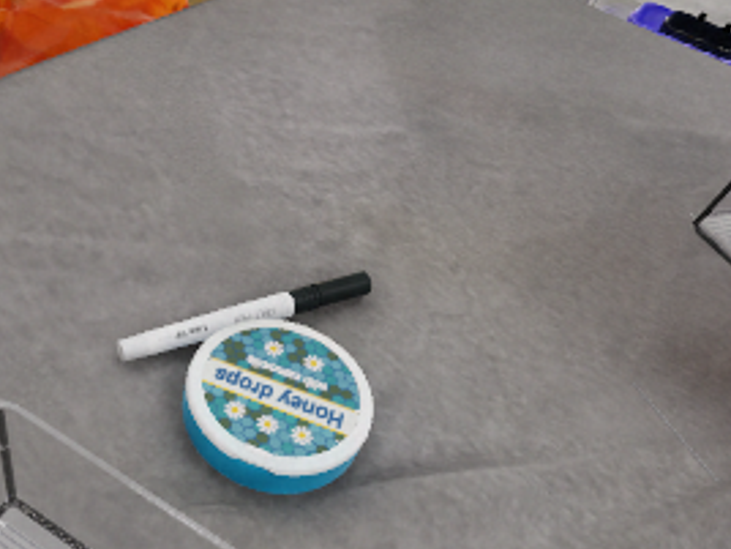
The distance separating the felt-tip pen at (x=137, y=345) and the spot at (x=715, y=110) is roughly 52.7 cm.
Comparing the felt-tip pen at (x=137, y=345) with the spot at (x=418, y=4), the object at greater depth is the spot at (x=418, y=4).
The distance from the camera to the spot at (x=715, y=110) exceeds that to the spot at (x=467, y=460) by 34.1 cm.
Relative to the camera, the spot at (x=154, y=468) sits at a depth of 25.0 cm.
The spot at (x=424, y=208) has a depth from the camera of 43.7 cm.
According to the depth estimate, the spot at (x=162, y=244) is 34.7 cm from the camera.
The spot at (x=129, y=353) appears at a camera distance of 28.0 cm.
